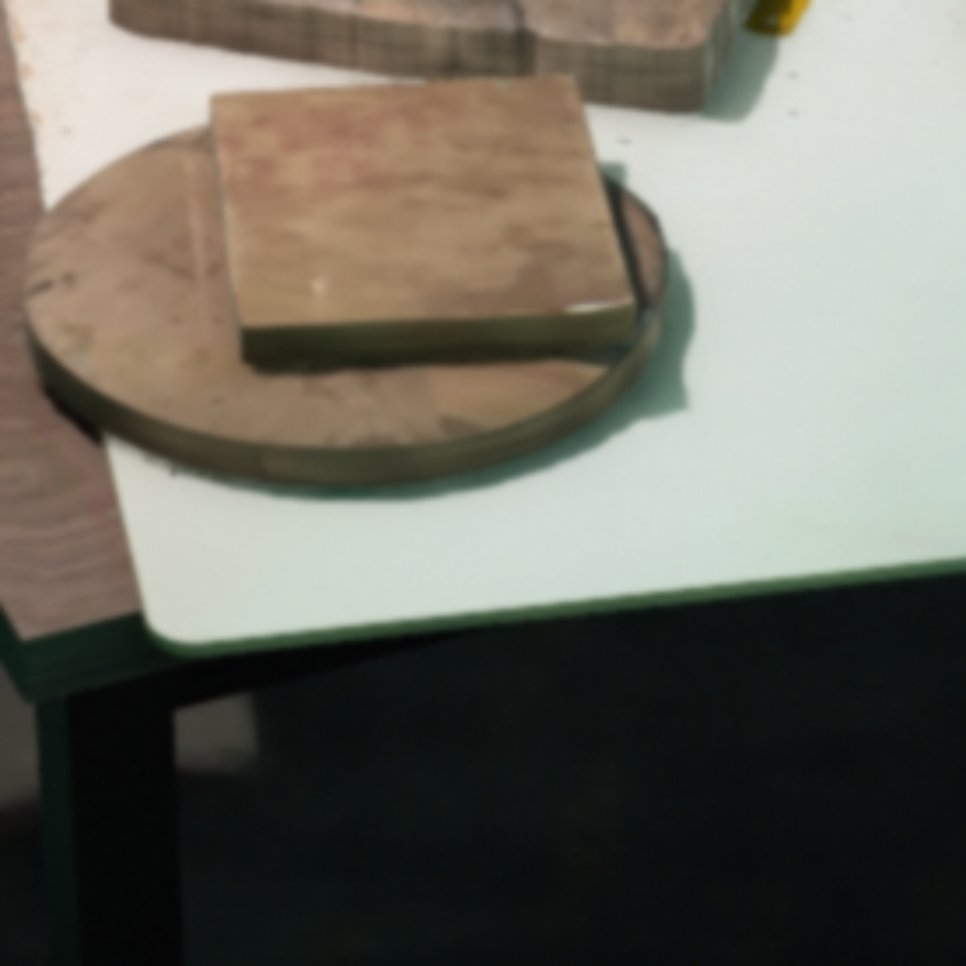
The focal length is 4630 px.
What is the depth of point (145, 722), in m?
1.853
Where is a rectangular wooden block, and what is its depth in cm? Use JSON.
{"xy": [432, 225], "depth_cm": 189.0}
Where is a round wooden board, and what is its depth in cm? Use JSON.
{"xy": [155, 313], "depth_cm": 187.3}
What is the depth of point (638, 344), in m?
1.854
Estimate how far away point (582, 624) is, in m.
2.895
